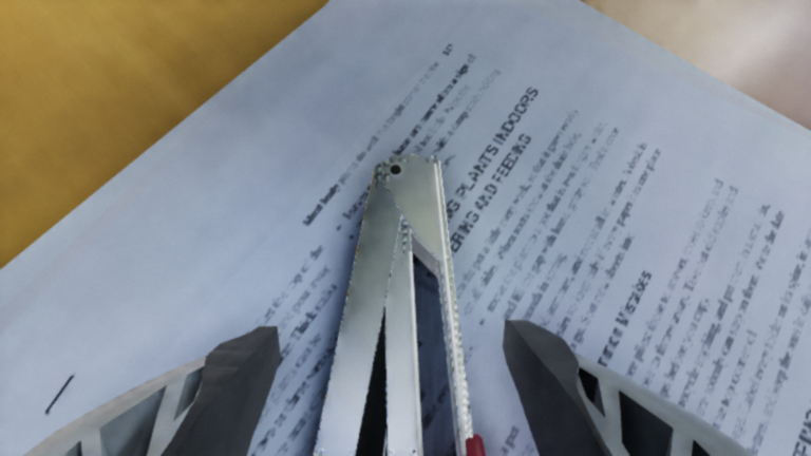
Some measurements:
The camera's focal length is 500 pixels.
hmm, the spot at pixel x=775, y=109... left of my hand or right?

Right for the spot at pixel x=775, y=109.

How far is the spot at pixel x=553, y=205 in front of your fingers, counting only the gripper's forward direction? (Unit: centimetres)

Approximately 4.4 cm.

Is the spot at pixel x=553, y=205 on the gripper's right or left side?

Right for the spot at pixel x=553, y=205.

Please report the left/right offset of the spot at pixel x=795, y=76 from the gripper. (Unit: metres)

From here, 0.129 m to the right.

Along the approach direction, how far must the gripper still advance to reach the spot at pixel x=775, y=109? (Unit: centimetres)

7.1 cm in the pointing direction.

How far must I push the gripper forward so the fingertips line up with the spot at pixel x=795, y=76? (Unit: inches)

Roughly 3.1 in ahead of the tips.

